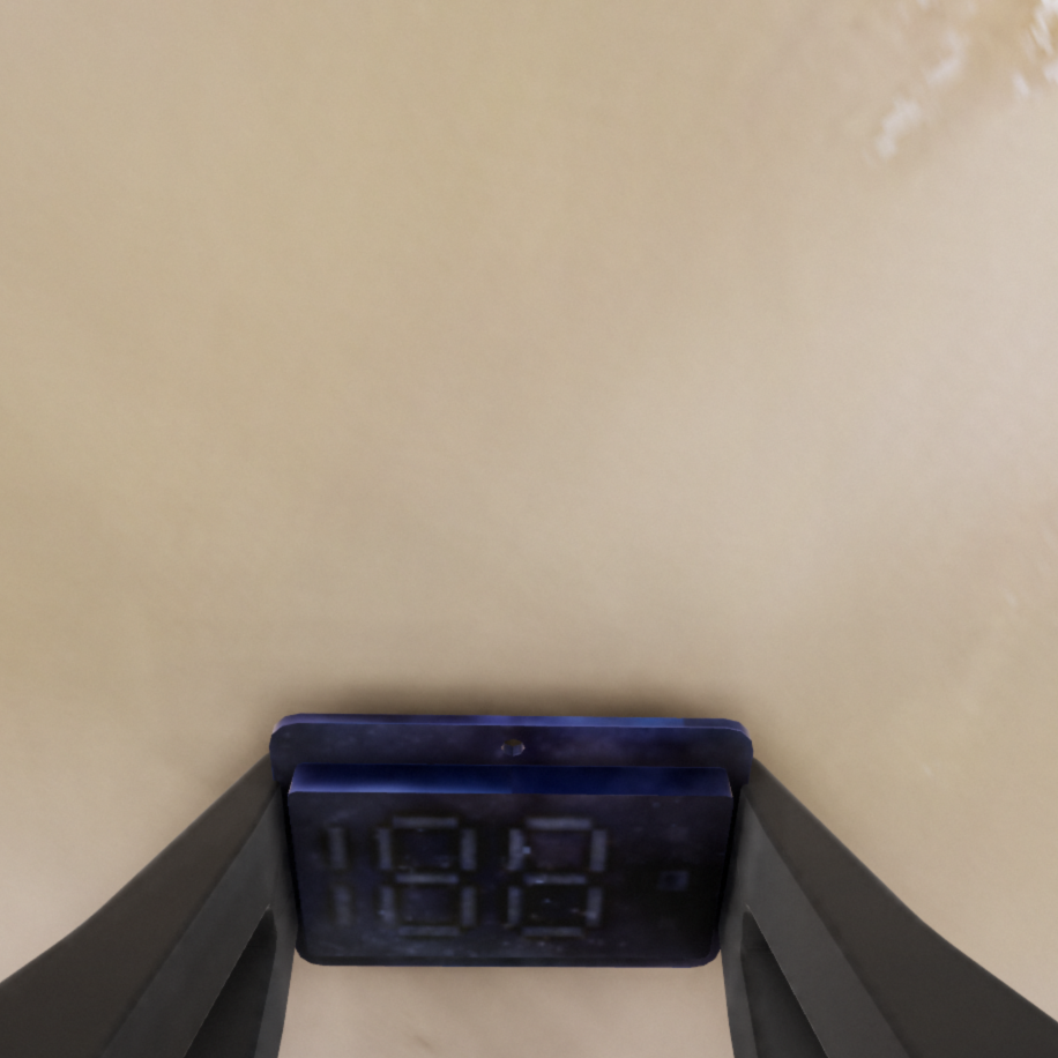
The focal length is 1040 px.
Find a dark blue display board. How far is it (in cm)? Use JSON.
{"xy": [535, 842], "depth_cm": 9.5}
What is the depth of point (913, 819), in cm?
11.5
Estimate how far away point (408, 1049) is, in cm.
13.1
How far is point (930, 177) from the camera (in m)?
0.081
